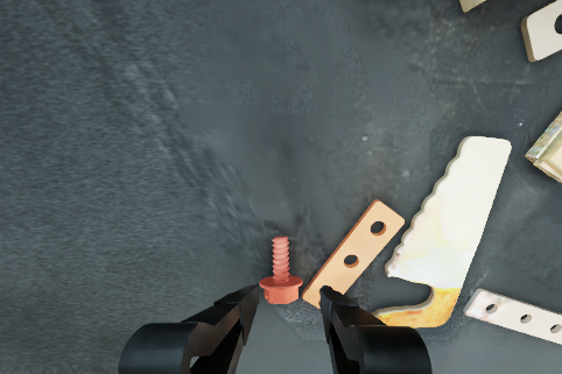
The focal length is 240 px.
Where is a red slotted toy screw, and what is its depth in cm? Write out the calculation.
Pixel: (276, 284)
Edges: (281, 236), (281, 303)
Span in the image = 303 - 236 = 67 px
Real span ≈ 5.1 cm
Depth = focal length × real span / span in the image = 240 × 5.1 / 67 = 18.3 cm
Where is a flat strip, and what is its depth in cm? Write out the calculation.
Pixel: (363, 240)
Edges: (315, 306), (390, 209)
Span in the image = √((390 - 315)² + (306 - 209)²) = 123 px
Real span ≈ 10.7 cm
Depth = focal length × real span / span in the image = 240 × 10.7 / 123 = 20.9 cm
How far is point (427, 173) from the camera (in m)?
0.192
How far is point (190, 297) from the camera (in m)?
0.221
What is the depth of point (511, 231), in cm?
20.8
